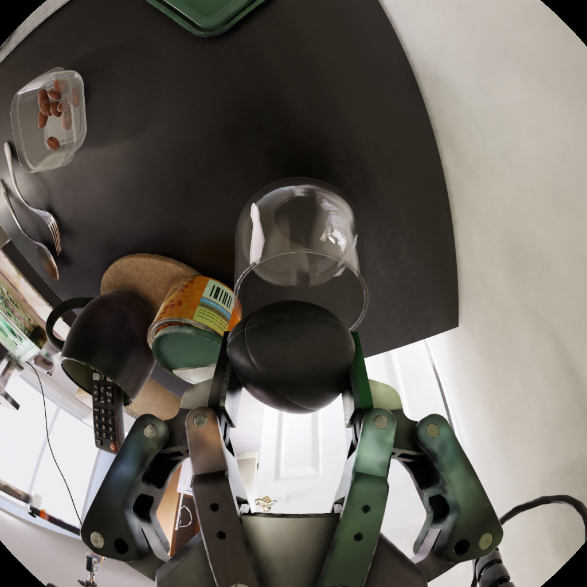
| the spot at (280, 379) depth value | 3.5 inches |
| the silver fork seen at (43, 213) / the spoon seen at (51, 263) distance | 3.0 inches |
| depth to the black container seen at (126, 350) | 8.2 inches |
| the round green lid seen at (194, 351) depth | 8.9 inches |
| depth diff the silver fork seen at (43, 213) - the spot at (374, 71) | 2.4 inches |
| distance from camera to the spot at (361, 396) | 3.5 inches |
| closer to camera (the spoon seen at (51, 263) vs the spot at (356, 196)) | The spot at (356, 196) |
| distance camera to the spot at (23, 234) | 8.5 inches |
